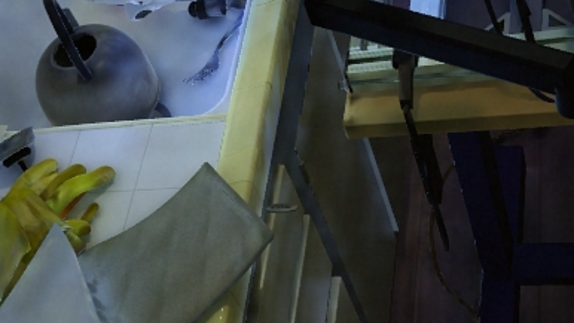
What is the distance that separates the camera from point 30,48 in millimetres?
1820

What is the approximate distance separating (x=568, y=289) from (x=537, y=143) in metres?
0.381

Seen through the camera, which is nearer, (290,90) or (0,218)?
(0,218)

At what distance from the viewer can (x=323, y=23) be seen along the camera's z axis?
2.452 ft

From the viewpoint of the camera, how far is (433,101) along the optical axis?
1.312 metres

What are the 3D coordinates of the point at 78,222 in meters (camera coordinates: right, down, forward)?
(-0.264, 0.077, 1.333)

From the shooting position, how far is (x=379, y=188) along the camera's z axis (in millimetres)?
2100

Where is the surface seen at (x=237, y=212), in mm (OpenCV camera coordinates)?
(-58, 59, 1244)

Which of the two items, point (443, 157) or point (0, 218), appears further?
point (443, 157)

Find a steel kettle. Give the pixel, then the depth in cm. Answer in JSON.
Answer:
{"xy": [100, 63], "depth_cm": 162.9}

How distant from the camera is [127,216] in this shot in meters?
1.347

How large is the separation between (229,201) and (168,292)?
130 mm

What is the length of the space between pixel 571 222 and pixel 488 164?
50.7 centimetres

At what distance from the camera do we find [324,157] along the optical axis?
1.698 metres

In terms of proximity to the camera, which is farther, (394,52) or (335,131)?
(335,131)

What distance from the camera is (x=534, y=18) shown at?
1.297m

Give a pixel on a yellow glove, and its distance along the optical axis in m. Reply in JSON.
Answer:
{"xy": [36, 204], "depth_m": 1.341}

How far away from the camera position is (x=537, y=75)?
0.652m

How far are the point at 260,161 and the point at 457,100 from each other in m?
0.255
